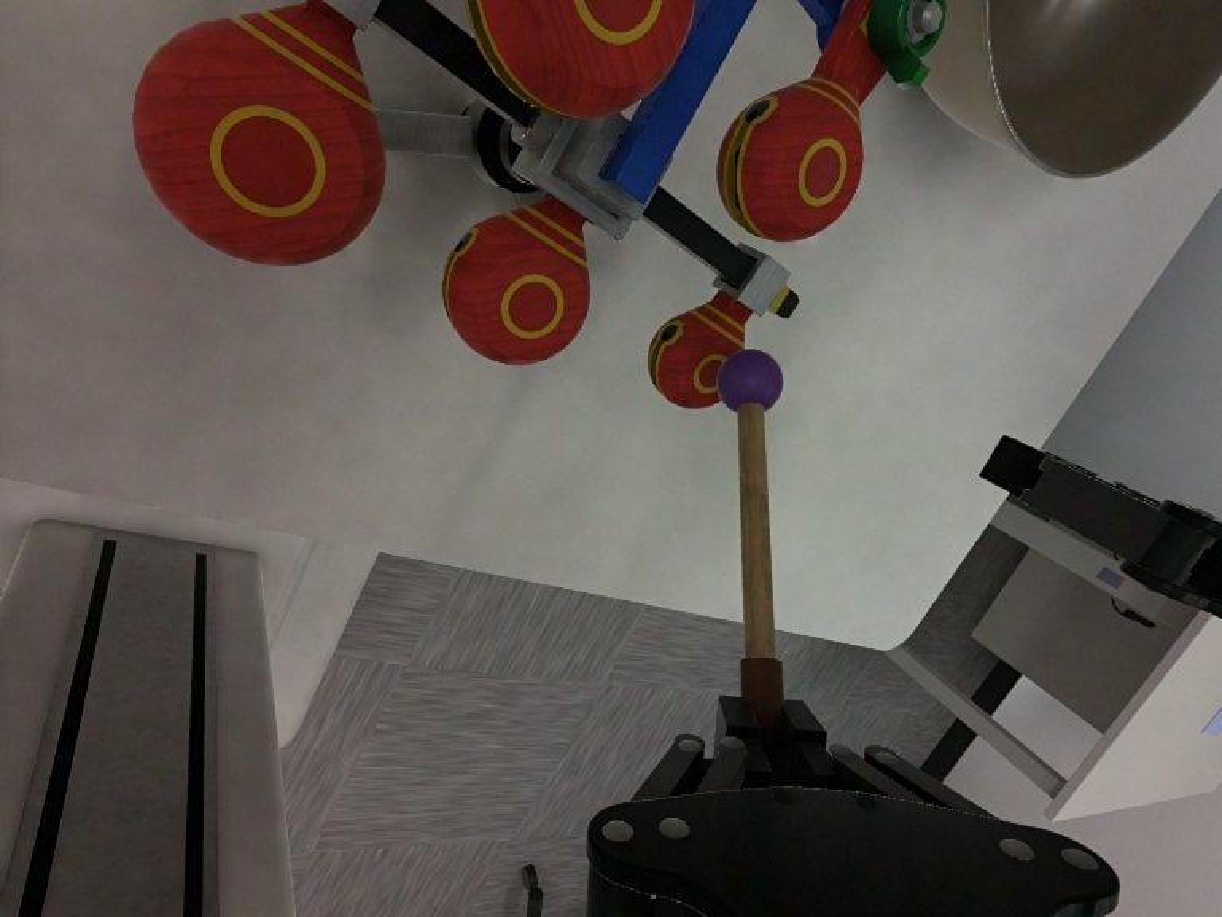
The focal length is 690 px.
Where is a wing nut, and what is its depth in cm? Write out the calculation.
Pixel: (891, 24)
Endpoints: (868, 44), (934, 44)
Span in pixels = 934 - 868 = 66 px
Physical span ~ 1.7 cm
Depth = focal length * physical span / span in pixels = 690 * 1.7 / 66 = 17.8 cm
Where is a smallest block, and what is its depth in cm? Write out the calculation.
Pixel: (715, 327)
Endpoints: (668, 400), (754, 248)
Span in pixels = sqrt((754 - 668)**2 + (400 - 248)**2) = 175 px
Physical span ~ 6.1 cm
Depth = focal length * physical span / span in pixels = 690 * 6.1 / 175 = 24.1 cm
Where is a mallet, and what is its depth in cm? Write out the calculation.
Pixel: (740, 392)
Endpoints: (750, 349), (750, 708)
Span in pixels = 708 - 349 = 359 px
Physical span ~ 10.8 cm
Depth = focal length * physical span / span in pixels = 690 * 10.8 / 359 = 20.8 cm
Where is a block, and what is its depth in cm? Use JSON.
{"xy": [535, 261], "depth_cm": 19.8}
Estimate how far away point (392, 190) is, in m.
0.296
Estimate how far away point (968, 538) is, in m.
0.647
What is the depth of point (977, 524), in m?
0.643
